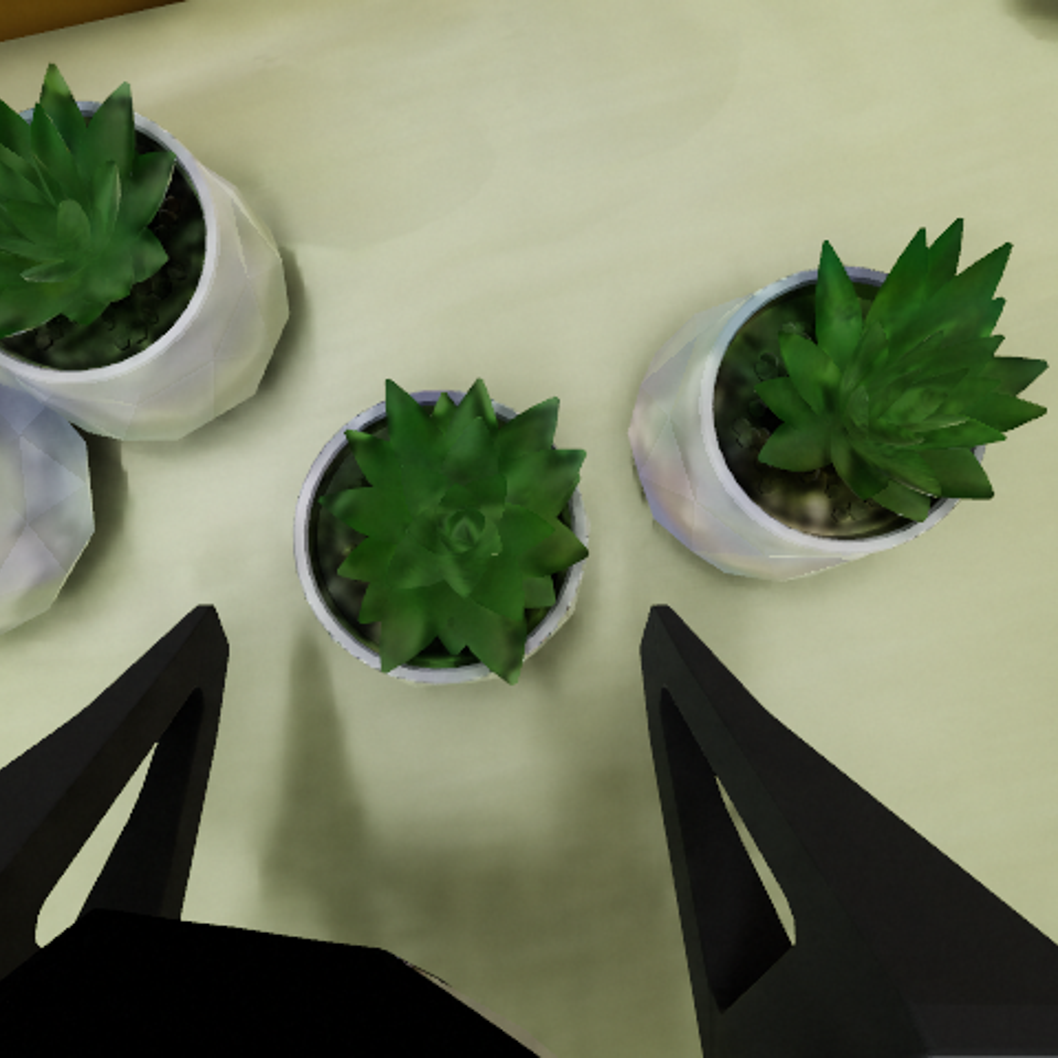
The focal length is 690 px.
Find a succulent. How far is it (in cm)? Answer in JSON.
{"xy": [426, 494], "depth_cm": 11.8}
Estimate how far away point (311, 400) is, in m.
0.174
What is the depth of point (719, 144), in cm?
17.8
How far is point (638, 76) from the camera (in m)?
0.179
